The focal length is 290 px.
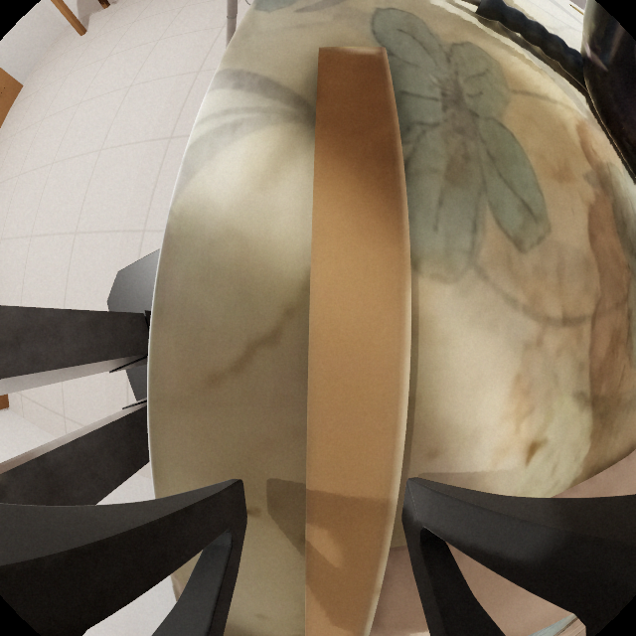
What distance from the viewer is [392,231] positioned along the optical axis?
68mm

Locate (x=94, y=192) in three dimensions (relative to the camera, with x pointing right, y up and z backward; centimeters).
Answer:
(-94.1, 53.0, -89.2)

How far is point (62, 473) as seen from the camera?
110 millimetres

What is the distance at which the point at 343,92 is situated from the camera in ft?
0.23

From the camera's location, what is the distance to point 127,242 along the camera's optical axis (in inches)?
34.89

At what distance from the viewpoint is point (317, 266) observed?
69 millimetres

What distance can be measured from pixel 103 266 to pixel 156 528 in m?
1.19

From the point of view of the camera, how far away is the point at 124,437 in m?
0.18

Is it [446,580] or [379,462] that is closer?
[446,580]

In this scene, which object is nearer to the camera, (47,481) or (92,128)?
(47,481)

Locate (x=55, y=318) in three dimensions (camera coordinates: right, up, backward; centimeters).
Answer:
(-19.1, 0.0, -15.1)

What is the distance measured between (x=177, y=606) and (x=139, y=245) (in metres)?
1.10

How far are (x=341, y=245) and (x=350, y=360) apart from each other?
0.03m

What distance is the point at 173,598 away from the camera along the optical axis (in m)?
0.39

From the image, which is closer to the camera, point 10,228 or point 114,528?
point 114,528

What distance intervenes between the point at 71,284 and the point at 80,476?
1.18m

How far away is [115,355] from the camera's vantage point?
21.3 centimetres

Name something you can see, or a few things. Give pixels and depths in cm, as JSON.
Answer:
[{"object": "long brown strip", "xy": [373, 430], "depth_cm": 6.8}]
